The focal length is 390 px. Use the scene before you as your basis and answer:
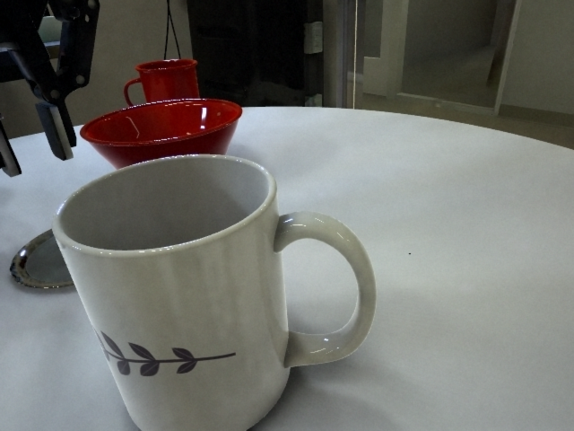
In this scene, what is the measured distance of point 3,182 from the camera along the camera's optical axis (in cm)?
42.4

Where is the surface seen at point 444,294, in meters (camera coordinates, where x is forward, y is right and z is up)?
(0.230, 0.093, -0.047)

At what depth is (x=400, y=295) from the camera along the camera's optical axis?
0.231 m

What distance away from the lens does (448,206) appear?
1.051ft

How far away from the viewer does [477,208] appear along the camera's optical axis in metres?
0.315

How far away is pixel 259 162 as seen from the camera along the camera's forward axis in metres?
0.430

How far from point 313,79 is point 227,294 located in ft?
5.306

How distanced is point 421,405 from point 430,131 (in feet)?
1.282

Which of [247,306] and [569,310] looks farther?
[569,310]

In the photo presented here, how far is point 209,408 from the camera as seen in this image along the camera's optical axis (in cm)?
14.8

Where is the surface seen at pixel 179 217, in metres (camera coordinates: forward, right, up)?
(0.193, -0.054, -0.001)

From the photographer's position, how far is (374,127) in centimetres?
51.5

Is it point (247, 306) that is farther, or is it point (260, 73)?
point (260, 73)

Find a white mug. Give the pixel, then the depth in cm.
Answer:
(194, 229), 19.8 cm

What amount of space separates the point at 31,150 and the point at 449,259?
532 millimetres

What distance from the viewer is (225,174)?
180 mm

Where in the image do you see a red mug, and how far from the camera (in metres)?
(160, 76), 0.547 metres

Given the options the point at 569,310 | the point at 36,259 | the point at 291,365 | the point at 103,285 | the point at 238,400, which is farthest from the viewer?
the point at 36,259

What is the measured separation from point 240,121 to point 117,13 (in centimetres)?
146.8
